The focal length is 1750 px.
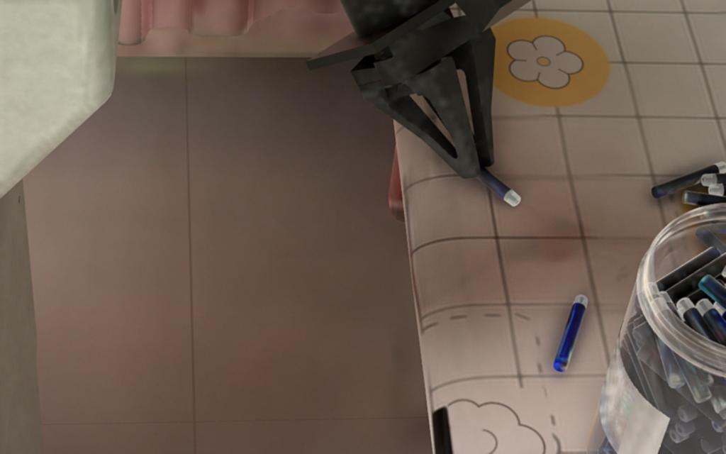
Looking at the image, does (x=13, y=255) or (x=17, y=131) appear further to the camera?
(x=13, y=255)

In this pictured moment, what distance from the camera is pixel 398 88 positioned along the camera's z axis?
0.979 metres

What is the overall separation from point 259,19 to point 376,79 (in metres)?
0.943

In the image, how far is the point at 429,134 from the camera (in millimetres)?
989

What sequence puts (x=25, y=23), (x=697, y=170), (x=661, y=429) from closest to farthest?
(x=25, y=23)
(x=661, y=429)
(x=697, y=170)

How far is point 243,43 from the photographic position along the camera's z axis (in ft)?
6.507

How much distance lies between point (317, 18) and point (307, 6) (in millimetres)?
83

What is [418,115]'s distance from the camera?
99.1 centimetres

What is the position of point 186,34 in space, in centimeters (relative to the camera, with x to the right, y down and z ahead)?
(-19.9, -21.7, 196.6)

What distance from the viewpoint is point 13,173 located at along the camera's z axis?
22.89 inches

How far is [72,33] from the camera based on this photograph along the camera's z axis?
53.6 cm

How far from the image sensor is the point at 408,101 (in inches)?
39.07

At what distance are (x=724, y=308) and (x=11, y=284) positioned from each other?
325mm

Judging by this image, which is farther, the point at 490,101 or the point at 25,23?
the point at 490,101

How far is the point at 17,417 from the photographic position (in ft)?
2.771

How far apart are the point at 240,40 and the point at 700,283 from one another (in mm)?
1251

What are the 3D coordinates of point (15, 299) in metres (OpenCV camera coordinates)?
(-0.164, 0.034, 0.823)

